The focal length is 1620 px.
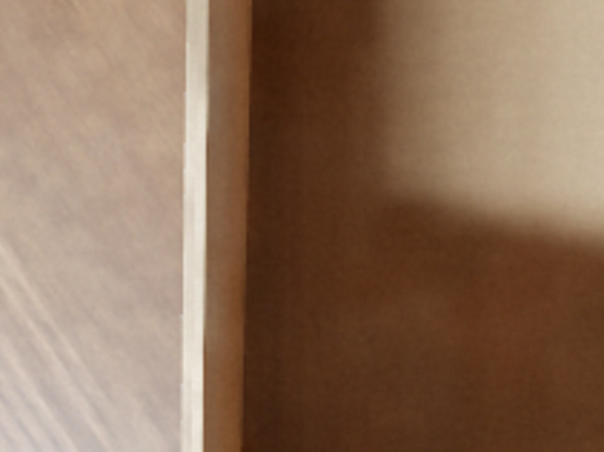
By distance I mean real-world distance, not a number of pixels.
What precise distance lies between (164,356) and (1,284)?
0.03m

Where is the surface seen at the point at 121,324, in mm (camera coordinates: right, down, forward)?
(-25, 14, 225)

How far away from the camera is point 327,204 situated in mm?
220

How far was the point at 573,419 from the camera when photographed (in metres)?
0.23

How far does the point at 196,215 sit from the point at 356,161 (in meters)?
0.10

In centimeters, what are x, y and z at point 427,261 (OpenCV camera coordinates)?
(1.7, 0.5, 22.1)

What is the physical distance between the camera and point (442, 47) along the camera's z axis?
217 mm

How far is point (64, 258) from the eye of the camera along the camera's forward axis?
22.3cm

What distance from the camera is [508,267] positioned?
0.727 feet

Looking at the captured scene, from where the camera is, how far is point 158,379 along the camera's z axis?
0.23 m

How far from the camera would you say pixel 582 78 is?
0.22 meters

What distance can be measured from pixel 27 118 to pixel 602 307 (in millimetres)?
83

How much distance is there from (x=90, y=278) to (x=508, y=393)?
0.197 ft

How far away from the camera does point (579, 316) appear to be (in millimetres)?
223

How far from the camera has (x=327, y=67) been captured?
0.22 metres

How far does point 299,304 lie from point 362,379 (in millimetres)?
14

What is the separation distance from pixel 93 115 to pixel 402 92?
42 millimetres

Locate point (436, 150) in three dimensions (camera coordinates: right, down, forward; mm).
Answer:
(18, -10, 219)
